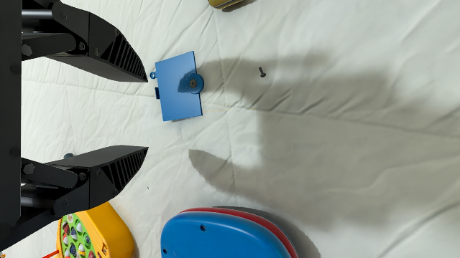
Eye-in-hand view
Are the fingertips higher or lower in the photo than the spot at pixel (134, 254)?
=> Higher
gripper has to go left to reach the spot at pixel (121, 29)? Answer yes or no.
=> Yes
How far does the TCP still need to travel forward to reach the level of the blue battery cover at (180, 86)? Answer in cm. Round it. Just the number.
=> 3
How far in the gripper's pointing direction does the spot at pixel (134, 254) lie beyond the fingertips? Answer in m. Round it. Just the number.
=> 0.09
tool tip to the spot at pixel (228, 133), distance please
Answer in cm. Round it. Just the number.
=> 8
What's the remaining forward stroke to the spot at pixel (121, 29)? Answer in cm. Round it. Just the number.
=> 7
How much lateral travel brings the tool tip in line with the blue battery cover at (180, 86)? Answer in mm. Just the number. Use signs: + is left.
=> -28
